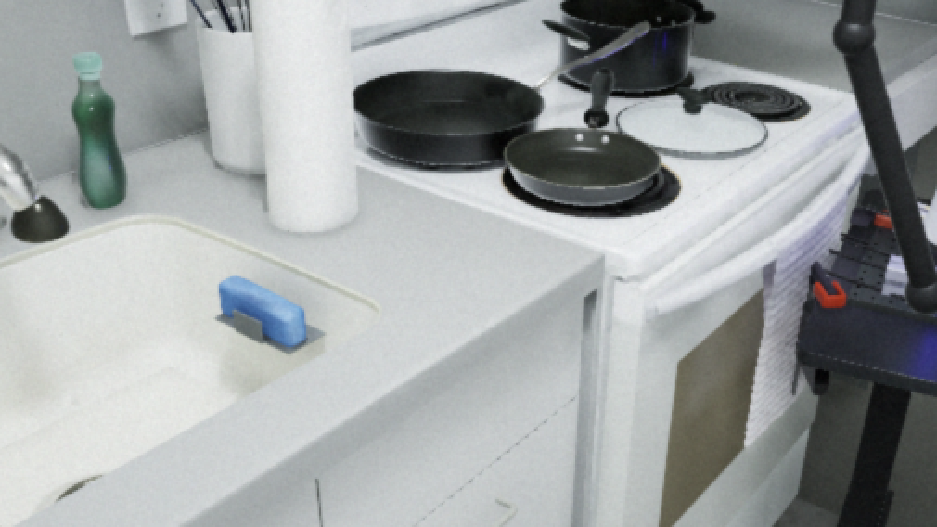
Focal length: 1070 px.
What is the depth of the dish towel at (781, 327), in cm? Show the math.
Actual size ≈ 37.0 cm
Opposite edges: (754, 439), (812, 200)
Apparent size = √((812 − 754)² + (439 − 200)²) = 246 px
Depth = focal length × actual size ÷ apparent size = 1070 × 37.0 ÷ 246 = 160.9 cm
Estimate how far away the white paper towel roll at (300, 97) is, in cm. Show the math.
Actual size ≈ 10.0 cm
Opposite edges: (260, 100), (352, 94)
Apparent size = √((352 − 260)² + (100 − 94)²) = 92 px
Depth = focal length × actual size ÷ apparent size = 1070 × 10.0 ÷ 92 = 116.3 cm
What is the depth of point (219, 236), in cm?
123.7
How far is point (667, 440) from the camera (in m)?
1.477
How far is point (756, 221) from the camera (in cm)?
149.9
